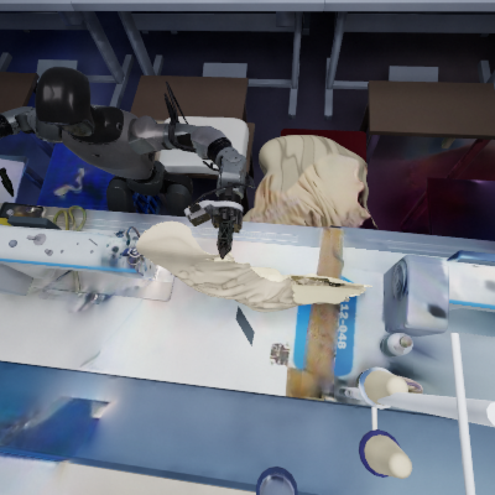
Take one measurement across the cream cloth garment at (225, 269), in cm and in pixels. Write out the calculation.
True size ≈ 46.4 cm
Edges: (138, 240), (327, 303)
Size in the image = √((327 − 138)² + (303 − 240)²) = 199 px
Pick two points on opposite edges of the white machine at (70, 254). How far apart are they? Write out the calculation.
True size ≈ 10.5 cm
Edges: (69, 269), (74, 231)
Size in the image = √((74 − 69)² + (269 − 231)²) = 38 px
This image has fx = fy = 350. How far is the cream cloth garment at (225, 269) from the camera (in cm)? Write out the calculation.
Distance = focal length × true size / size in the image = 350 × 46.4 / 199 = 81.6 cm
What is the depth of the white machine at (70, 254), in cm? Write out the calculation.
Distance = focal length × true size / size in the image = 350 × 10.5 / 38 = 96.7 cm
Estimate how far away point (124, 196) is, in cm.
133.8
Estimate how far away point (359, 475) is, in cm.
93.5
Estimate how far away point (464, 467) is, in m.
0.348
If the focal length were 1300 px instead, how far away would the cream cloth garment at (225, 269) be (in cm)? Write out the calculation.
Distance = focal length × true size / size in the image = 1300 × 46.4 / 199 = 303.1 cm
